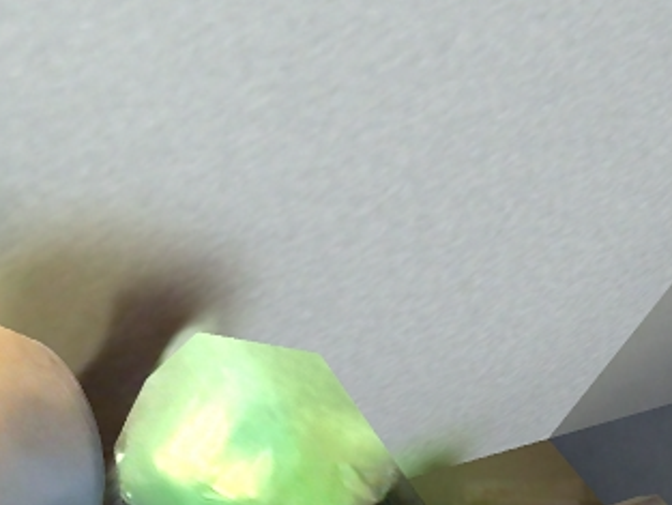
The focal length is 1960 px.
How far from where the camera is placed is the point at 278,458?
1.66 metres

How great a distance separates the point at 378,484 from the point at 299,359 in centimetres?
15.2

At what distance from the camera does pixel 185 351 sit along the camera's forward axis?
68.46 inches

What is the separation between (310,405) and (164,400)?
0.14 meters

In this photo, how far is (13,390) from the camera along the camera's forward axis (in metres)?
1.20

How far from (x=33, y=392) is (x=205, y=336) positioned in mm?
568

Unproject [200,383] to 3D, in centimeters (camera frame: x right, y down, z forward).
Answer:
(-11.7, 11.3, 168.7)

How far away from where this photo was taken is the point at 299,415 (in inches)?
67.37

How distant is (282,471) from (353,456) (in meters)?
0.08

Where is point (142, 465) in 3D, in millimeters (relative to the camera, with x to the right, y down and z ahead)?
(-162, 179, 1634)

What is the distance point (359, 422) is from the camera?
5.807ft

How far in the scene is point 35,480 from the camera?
1184mm

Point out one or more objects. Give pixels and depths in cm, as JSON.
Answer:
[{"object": "green plastic bag", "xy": [278, 424], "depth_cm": 168.7}]

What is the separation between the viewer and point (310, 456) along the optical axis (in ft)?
5.52

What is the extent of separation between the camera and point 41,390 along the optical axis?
1.21 metres
